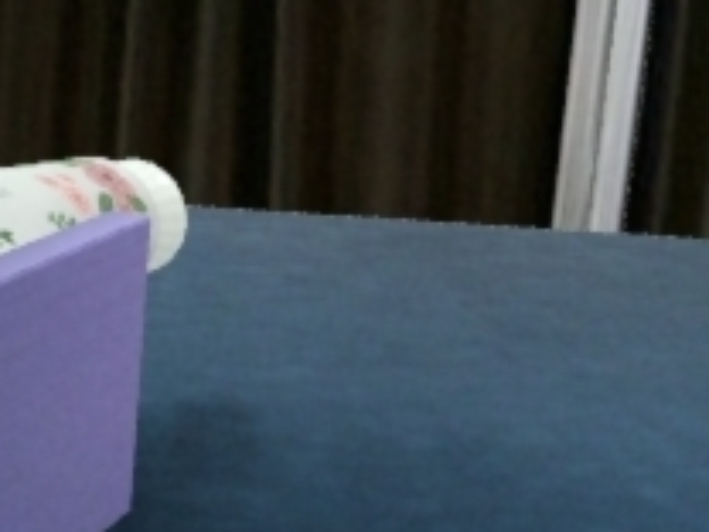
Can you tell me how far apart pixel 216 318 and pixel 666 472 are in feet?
0.562

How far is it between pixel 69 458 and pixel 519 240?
1.293 ft

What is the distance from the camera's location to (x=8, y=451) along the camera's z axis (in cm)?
33.8

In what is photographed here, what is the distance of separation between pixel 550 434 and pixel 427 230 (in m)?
0.258

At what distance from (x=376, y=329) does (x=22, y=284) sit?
0.258 metres

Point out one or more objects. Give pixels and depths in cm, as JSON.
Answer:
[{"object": "purple holder", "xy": [46, 373], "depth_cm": 34.8}]

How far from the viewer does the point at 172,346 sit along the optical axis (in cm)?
53.8

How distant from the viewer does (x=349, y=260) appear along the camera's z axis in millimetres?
670

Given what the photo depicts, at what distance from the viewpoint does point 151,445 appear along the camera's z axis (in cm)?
45.0

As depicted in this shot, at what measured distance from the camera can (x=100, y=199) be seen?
410 millimetres

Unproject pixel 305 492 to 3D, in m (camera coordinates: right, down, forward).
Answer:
(-0.012, 0.056, 0.428)

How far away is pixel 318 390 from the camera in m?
0.508

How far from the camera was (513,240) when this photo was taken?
734mm

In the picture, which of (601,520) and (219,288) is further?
(219,288)

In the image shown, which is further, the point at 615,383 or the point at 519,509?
the point at 615,383

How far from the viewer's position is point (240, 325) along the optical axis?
0.567 metres

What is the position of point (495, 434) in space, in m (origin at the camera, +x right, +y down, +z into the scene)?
(0.039, 0.047, 0.484)

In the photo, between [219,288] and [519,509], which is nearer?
[519,509]
